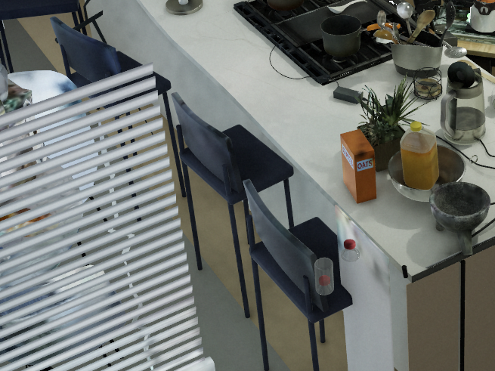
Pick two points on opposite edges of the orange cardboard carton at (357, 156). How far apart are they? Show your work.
Actual span ≈ 25.5 cm
Opposite edges: (356, 130), (361, 202)
Apparent span = √((361 - 356)² + (202 - 130)²) = 72 px
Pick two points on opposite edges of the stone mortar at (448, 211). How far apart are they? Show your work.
Actual span ≈ 17.4 cm
Opposite edges: (430, 204), (479, 223)
Apparent span = √((479 - 430)² + (223 - 204)²) = 53 px
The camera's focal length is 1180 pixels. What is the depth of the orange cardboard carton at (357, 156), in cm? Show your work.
Depth = focal length · actual span / apparent span = 1180 · 25.5 / 72 = 417.9 cm
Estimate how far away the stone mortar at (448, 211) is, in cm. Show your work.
Depth = focal length · actual span / apparent span = 1180 · 17.4 / 53 = 387.4 cm
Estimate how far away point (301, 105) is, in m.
4.667
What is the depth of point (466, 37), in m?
5.303
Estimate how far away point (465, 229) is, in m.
3.898
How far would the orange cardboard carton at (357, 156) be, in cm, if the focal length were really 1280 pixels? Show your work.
Depth = focal length · actual span / apparent span = 1280 · 25.5 / 72 = 453.3 cm
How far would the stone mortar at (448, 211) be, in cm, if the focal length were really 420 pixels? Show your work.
Depth = focal length · actual span / apparent span = 420 · 17.4 / 53 = 137.9 cm
